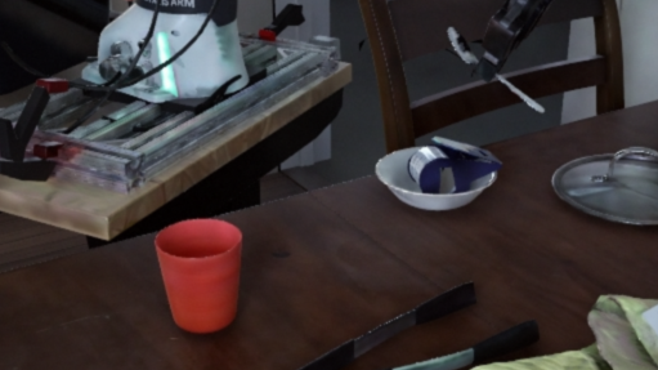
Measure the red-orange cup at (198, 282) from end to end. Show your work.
True span ≈ 10.4 cm
Edge pixels: (198, 219), (198, 332)
Apparent span = 332 - 219 = 113 px
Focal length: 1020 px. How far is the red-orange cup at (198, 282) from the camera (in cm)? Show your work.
Distance from the camera = focal length × true span / apparent span = 1020 × 10.4 / 113 = 93.9 cm
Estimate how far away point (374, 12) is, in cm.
121.8
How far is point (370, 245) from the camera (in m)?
1.063
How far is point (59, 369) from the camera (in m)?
0.866
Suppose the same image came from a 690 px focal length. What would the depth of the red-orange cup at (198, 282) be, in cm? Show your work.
Distance from the camera = focal length × true span / apparent span = 690 × 10.4 / 113 = 63.5 cm
